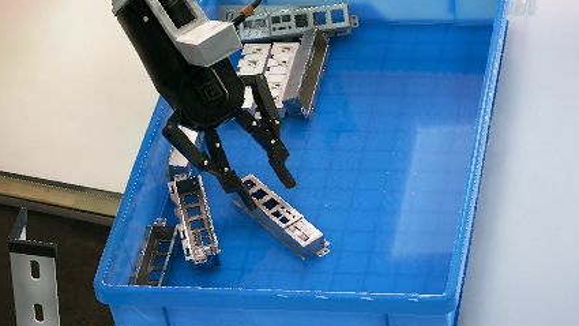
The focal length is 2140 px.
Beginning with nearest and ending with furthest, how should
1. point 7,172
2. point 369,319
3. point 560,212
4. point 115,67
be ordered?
point 369,319 < point 560,212 < point 7,172 < point 115,67

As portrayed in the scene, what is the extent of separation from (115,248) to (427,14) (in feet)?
1.710

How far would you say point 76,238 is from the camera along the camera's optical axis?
2.577 m

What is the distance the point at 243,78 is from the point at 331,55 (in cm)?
21.8

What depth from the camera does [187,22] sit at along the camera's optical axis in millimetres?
2172

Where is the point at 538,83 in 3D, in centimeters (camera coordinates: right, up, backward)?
(27.0, 8.5, -231.8)

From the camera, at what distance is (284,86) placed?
2339 mm

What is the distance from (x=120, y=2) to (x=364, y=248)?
0.351m

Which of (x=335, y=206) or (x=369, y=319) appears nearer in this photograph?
(x=369, y=319)

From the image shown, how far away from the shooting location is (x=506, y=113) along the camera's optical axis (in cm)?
228.7

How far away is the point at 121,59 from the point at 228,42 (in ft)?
2.652

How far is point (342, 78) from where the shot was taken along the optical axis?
2363 millimetres

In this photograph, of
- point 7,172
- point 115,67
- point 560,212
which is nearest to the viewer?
point 560,212

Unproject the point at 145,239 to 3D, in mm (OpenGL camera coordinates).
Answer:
(-146, -77, -2167)

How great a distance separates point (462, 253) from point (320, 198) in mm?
239

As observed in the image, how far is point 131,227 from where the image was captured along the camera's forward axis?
7.023ft

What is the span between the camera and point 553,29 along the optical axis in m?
2.388

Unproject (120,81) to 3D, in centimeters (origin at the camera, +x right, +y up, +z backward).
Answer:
(-22.5, 10.9, -286.1)

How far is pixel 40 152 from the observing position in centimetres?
275.4

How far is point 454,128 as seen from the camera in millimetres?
2273

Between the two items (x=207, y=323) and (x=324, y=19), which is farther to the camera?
(x=324, y=19)

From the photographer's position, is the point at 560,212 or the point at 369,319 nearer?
the point at 369,319

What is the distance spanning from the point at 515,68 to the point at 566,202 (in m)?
0.229
